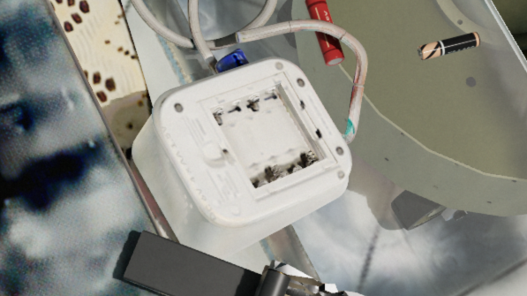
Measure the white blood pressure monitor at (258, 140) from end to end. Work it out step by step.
True size ≈ 12.2 cm
Edges: (154, 198), (322, 105)
Apparent size = √((322 − 154)² + (198 − 105)²) = 192 px
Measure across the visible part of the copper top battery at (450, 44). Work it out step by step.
True size ≈ 4.6 cm
Edges: (417, 53), (480, 38)
Apparent size = √((480 − 417)² + (53 − 38)²) = 65 px
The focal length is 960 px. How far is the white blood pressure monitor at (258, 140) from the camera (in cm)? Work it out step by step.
Depth = focal length × true size / apparent size = 960 × 12.2 / 192 = 61.0 cm
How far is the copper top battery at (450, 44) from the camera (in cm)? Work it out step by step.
Depth = focal length × true size / apparent size = 960 × 4.6 / 65 = 67.9 cm
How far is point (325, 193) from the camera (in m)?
0.605
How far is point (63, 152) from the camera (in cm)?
44.0
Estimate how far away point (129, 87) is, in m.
0.645
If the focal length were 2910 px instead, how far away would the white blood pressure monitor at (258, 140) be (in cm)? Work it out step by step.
Depth = focal length × true size / apparent size = 2910 × 12.2 / 192 = 184.9 cm
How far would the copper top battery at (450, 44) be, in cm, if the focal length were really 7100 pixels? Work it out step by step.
Depth = focal length × true size / apparent size = 7100 × 4.6 / 65 = 502.5 cm
